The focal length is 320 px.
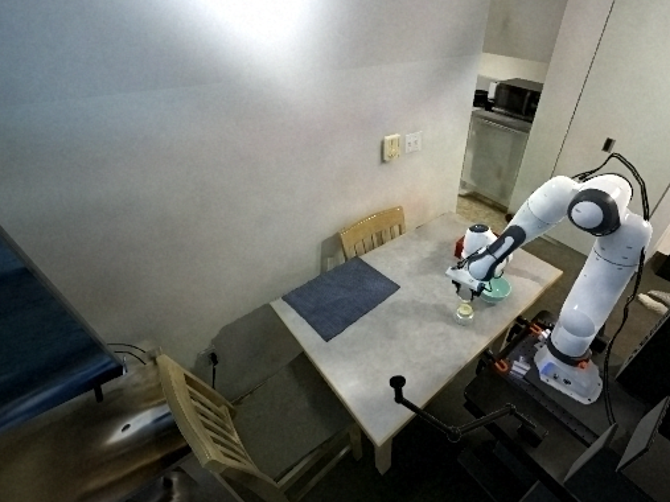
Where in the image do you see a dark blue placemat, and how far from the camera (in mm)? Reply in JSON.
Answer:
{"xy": [321, 300], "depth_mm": 1458}

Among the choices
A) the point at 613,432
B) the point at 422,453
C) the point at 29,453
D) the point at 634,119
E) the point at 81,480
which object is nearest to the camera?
the point at 613,432

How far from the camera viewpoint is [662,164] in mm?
1761

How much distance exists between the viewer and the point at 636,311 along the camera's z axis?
1.982 meters

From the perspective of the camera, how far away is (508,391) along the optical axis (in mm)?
1041

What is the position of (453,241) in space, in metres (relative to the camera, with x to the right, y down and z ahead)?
(0.694, -0.049, 1.681)

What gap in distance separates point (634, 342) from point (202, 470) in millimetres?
2543

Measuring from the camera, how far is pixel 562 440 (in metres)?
0.896

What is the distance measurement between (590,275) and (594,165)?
2121 mm

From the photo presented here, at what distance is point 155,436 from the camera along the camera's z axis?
1.157 metres

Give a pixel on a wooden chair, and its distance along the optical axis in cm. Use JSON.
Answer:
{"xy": [301, 406], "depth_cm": 142.6}

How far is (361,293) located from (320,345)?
0.302 m

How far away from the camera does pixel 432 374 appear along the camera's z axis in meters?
1.114

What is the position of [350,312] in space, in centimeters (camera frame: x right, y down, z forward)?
(10.0, 26.7, 138.5)

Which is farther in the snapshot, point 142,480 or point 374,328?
point 374,328

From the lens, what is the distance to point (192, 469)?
1.153 meters

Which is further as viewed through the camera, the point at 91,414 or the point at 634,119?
the point at 634,119

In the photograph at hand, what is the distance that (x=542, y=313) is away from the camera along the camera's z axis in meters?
1.262

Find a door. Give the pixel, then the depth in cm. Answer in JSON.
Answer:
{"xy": [668, 114], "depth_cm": 165.0}

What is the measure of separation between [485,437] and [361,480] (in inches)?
26.26
